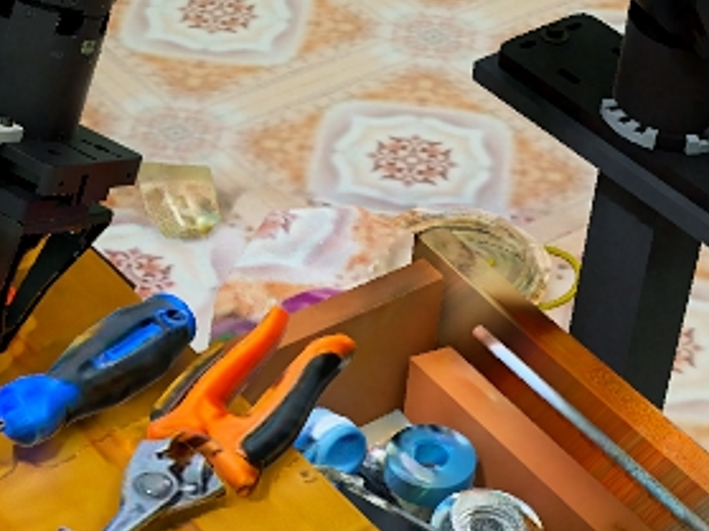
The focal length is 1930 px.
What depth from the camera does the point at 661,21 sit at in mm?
907

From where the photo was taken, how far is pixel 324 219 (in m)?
1.614

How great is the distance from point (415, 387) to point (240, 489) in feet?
0.771

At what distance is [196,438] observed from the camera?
0.798m

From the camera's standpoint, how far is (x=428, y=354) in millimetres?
1002

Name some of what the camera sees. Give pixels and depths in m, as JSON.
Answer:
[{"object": "orange handled pliers", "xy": [247, 443], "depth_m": 0.797}, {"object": "blue handled screwdriver", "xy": [90, 364], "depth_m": 0.800}]

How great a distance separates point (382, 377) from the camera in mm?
1001

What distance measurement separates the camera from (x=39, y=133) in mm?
781

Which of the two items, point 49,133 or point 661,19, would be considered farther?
point 661,19

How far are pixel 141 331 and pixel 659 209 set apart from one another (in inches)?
11.53

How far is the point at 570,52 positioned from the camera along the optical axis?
103.7 cm

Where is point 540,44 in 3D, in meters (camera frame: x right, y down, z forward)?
(0.100, -0.120, 1.041)

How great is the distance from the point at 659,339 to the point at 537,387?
0.154 m

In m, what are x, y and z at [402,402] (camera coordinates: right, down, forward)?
(0.026, 0.073, 1.026)

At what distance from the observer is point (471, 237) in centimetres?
215.8

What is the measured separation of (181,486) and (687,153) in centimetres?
33.6
